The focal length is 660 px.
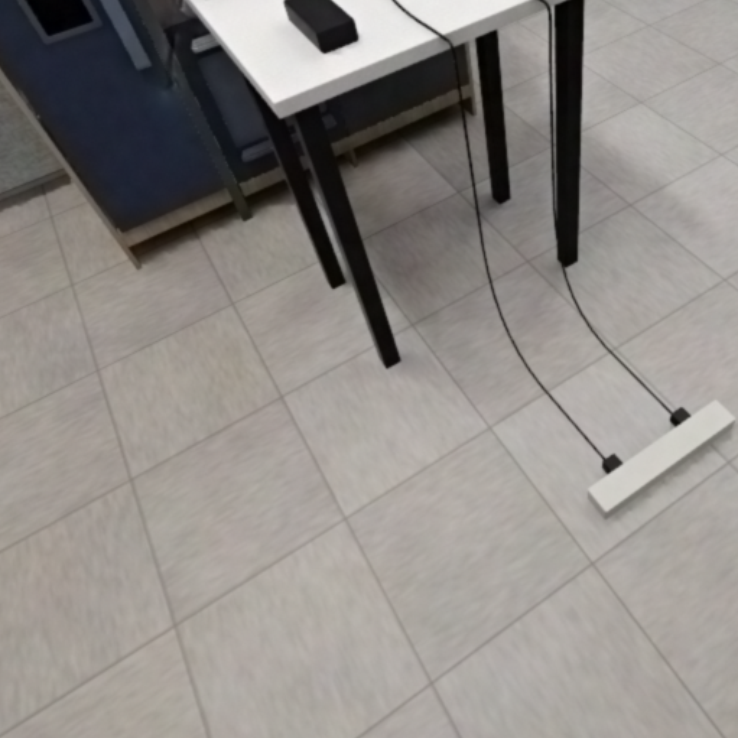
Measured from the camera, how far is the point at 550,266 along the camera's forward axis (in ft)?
4.718

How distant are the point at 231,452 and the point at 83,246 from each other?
80.8 cm

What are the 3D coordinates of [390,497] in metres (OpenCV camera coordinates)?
(0.052, 0.220, 1.229)

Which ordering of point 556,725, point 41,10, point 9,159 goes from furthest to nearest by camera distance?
point 9,159, point 41,10, point 556,725

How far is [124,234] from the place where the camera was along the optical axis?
64.91 inches

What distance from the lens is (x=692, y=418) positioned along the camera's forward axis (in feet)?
3.692

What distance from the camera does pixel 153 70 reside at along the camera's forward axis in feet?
4.576

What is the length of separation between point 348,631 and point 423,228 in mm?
903

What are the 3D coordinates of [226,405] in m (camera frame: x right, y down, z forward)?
(-0.270, 0.060, 1.432)

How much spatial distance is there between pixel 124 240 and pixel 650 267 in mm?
1217

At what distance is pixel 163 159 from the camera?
1545mm

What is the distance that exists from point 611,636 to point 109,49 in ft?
4.542

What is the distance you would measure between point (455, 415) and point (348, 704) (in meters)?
0.498

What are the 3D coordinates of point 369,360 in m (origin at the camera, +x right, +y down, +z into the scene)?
(0.013, -0.027, 1.410)

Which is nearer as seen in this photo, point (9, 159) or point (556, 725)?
point (556, 725)

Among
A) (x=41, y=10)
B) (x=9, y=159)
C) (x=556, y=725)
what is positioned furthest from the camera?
(x=9, y=159)

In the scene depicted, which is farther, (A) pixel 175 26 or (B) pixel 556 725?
(A) pixel 175 26

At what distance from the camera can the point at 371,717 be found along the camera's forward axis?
1048 mm

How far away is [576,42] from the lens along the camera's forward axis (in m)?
0.994

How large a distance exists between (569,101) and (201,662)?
1.096 meters

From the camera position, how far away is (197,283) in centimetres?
165.5

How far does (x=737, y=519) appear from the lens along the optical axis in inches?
41.25

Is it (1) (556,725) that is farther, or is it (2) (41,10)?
(2) (41,10)
